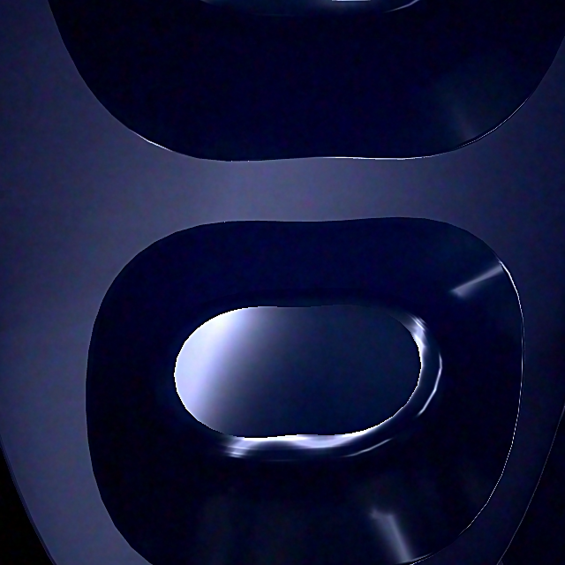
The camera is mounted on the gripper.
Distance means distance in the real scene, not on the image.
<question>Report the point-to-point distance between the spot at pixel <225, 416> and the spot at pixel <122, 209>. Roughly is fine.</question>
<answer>5cm</answer>
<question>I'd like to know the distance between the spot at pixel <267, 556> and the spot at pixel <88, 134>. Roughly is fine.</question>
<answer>7cm</answer>
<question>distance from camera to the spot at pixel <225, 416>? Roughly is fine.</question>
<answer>10cm</answer>
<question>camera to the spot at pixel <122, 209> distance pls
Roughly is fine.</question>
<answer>7cm</answer>
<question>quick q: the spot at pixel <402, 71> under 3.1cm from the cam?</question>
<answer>No</answer>
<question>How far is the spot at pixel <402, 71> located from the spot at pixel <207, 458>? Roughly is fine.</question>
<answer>7cm</answer>
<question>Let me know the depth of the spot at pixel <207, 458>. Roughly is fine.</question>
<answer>10cm</answer>
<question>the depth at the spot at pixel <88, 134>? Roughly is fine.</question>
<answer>7cm</answer>
